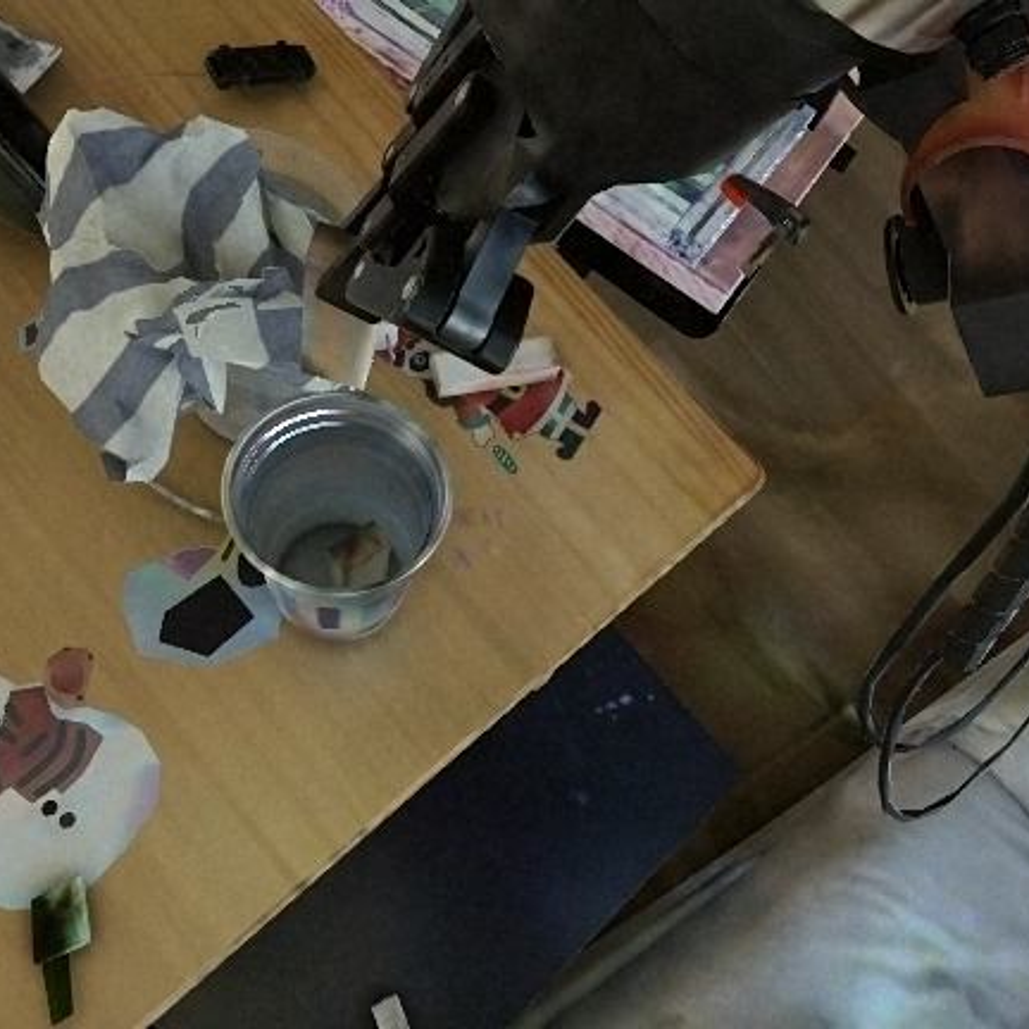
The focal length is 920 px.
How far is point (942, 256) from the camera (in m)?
0.187
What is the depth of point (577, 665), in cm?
107.3
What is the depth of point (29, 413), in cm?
49.9
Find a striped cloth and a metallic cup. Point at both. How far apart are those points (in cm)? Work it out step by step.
Striped cloth: at (196, 222), depth ~ 42.8 cm
Metallic cup: at (267, 491), depth ~ 43.5 cm
Gap across the image ~ 12.9 cm
Depth gap = 43.5 - 42.8 = 0.7 cm
Straight-line distance = sqrt(gap across the image**2 + depth gap**2) = sqrt(12.9**2 + 0.7**2) = 12.9 cm
